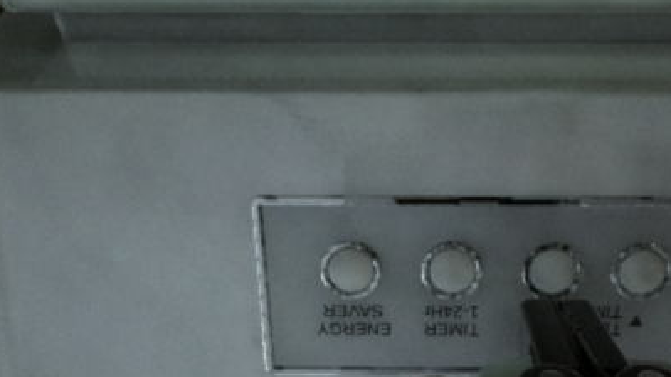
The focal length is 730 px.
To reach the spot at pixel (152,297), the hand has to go left.
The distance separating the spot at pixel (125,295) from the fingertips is 10.9 cm.
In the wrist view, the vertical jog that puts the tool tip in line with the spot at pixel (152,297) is 0.2 cm up.
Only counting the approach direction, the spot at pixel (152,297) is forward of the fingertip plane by 2.3 cm.
